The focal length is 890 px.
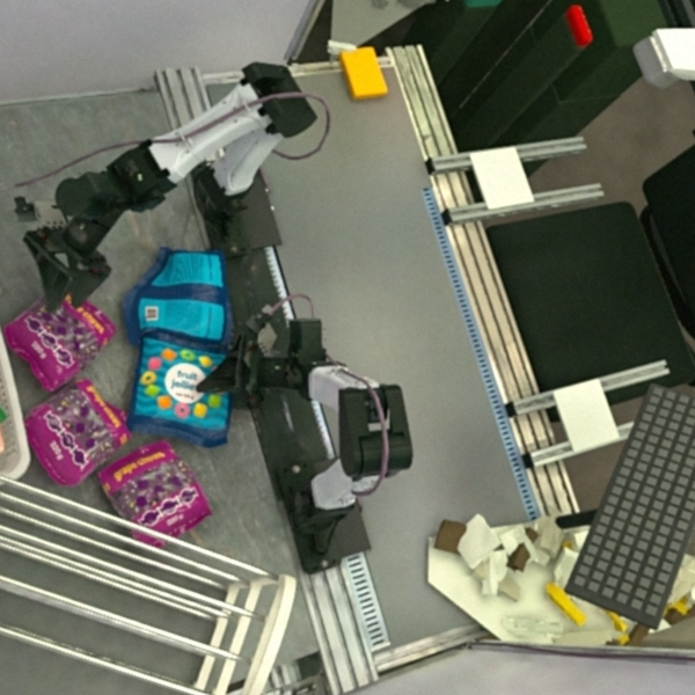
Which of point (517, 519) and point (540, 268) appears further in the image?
point (540, 268)

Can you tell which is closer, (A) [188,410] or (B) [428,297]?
(A) [188,410]

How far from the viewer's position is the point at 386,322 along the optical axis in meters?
1.785

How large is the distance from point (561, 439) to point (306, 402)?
4.237 ft

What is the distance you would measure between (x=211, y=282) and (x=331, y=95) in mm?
532

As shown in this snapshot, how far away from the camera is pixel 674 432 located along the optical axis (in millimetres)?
1518

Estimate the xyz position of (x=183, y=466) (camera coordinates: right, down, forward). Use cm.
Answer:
(-27.9, 20.2, 152.2)

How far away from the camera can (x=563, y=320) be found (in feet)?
7.252

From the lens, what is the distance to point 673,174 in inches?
89.13

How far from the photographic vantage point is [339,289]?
1772 millimetres

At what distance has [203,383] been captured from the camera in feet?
5.072

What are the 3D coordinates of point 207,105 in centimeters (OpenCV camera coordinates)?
(-27.9, -48.2, 179.3)

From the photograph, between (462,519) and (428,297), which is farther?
(428,297)

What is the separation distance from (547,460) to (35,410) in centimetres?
97.4

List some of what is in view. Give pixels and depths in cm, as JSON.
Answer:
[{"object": "blue candy bag", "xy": [159, 401], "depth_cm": 154.0}, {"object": "yellow rectangular block", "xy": [366, 66], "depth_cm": 191.3}, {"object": "purple candy bag", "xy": [78, 446], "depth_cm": 146.2}]

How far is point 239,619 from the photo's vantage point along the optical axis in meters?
1.349

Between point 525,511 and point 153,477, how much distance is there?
740mm

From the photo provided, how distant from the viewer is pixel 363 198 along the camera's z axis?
1847 millimetres
